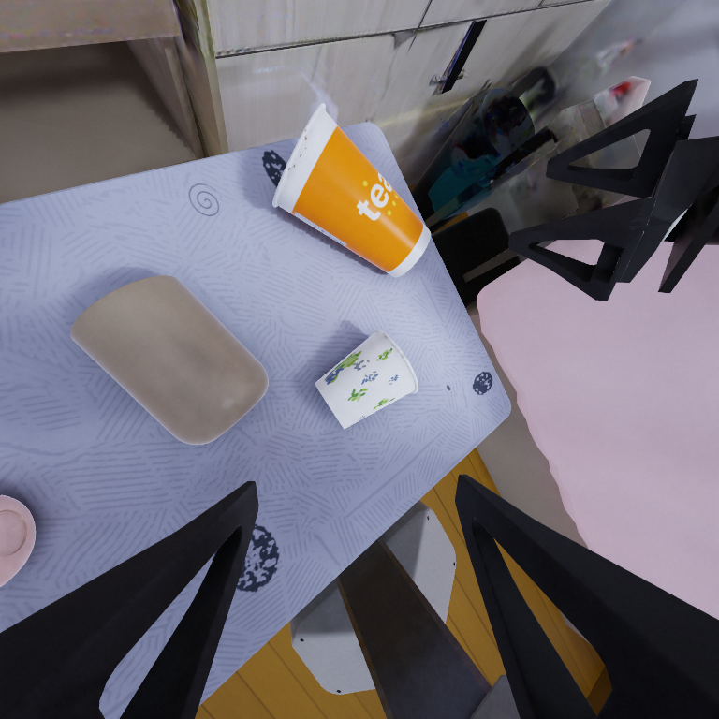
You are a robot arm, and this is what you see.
Compute the depth of the taupe cylindrical container located at column 152, row 344 in camera coordinates. Measure in inches.
About 6.3 inches
The taupe cylindrical container located at column 152, row 344 and the white paper cup located at column 344, row 390: distance? Measure in inches.
About 5.4 inches
Which sits in front relative to the camera, the spot at pixel column 123, row 116 or the orange paper cup located at column 377, row 216?
The orange paper cup located at column 377, row 216
Answer this for the image: the spot at pixel column 512, row 428 closer to the camera than the white paper cup located at column 344, row 390? Reply YES or NO.
NO
which one closer to camera, the spot at pixel column 122, row 557 or the spot at pixel column 416, row 463?
The spot at pixel column 122, row 557
